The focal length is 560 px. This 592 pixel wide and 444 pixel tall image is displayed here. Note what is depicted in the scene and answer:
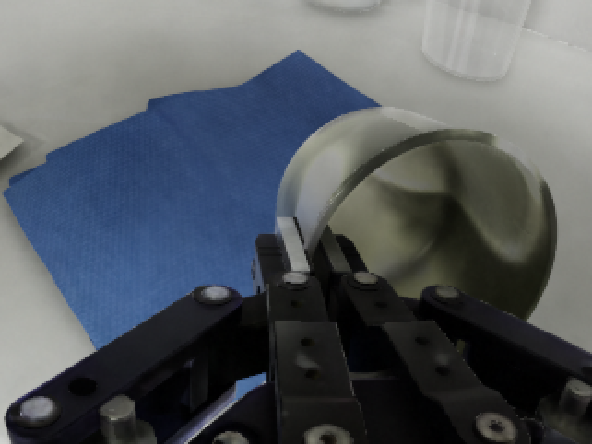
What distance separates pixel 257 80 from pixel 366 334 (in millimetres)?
318

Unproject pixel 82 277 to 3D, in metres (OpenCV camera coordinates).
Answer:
(-0.106, 0.027, 0.263)

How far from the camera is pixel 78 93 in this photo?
1.305ft

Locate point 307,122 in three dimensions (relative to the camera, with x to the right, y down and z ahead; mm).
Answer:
(8, -66, 372)

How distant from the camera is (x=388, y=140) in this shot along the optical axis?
15.1 cm

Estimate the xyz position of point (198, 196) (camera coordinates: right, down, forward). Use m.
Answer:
(-0.055, -0.015, 0.313)

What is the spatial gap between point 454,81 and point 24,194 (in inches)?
13.41

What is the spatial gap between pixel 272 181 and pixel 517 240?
17.2cm

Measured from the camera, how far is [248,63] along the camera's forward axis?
0.44 metres

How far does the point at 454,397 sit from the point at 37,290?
9.41 inches

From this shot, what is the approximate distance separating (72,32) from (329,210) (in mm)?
434

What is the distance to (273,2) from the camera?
0.54 metres

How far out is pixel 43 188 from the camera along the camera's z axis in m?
0.30

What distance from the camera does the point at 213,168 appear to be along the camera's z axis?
0.33 meters

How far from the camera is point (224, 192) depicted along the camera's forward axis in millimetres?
317

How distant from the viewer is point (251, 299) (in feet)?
0.42

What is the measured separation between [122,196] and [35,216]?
5.1cm

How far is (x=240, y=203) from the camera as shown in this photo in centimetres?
31.1
